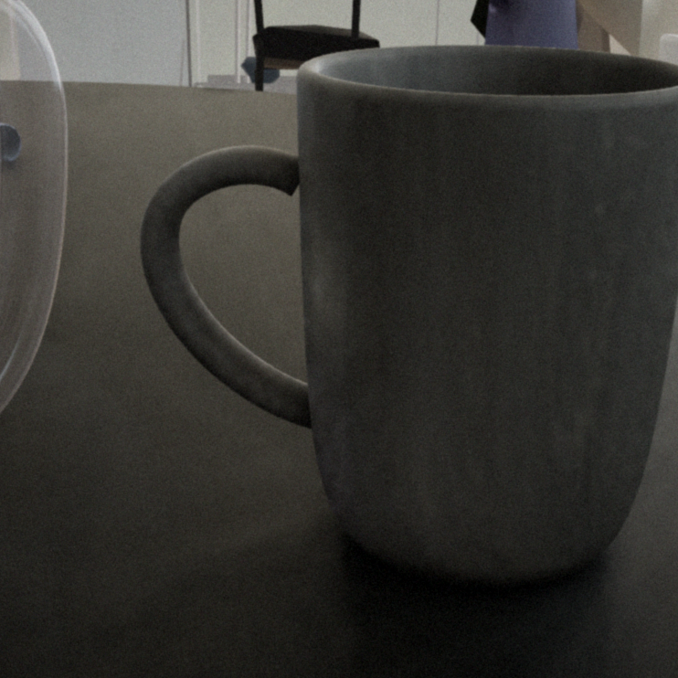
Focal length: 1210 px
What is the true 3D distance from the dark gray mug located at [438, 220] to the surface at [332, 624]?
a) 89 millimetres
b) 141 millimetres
a) 89 millimetres
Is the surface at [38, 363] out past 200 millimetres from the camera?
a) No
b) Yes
b) Yes
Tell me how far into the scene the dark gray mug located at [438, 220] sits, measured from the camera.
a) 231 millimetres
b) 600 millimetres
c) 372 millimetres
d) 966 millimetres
a) 231 millimetres
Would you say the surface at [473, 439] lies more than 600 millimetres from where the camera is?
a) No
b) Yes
a) No
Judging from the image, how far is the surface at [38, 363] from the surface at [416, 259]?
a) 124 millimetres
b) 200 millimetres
b) 200 millimetres
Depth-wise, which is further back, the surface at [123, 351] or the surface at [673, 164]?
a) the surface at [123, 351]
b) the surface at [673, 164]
a) the surface at [123, 351]
